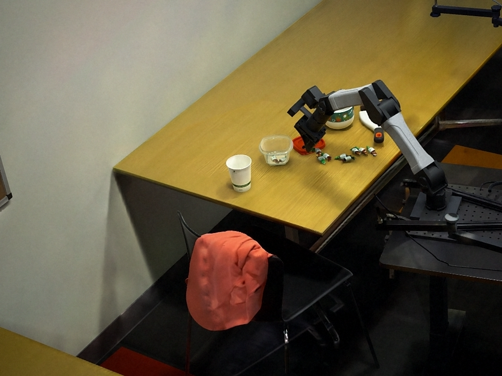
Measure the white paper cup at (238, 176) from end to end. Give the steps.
Actual size ≈ 13.0 cm
Edge pixels: (238, 154), (238, 191)
Size in the image = 191 - 154 = 37 px
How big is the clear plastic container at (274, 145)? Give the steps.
Actual size ≈ 11.6 cm
Edge pixels: (259, 150), (291, 150)
Size in the image = 291 - 259 = 32 px
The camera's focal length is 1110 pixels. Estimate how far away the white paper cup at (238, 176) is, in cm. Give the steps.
Depth = focal length * actual size / size in the image = 1110 * 13.0 / 37 = 390.0 cm
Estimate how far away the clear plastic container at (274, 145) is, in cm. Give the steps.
Depth = focal length * actual size / size in the image = 1110 * 11.6 / 32 = 402.4 cm
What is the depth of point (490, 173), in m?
3.810
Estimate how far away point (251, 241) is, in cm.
348.6
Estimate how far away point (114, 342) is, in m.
4.398
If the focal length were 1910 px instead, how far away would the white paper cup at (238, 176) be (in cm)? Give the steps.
Depth = focal length * actual size / size in the image = 1910 * 13.0 / 37 = 671.1 cm
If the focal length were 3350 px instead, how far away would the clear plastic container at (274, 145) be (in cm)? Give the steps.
Depth = focal length * actual size / size in the image = 3350 * 11.6 / 32 = 1214.4 cm
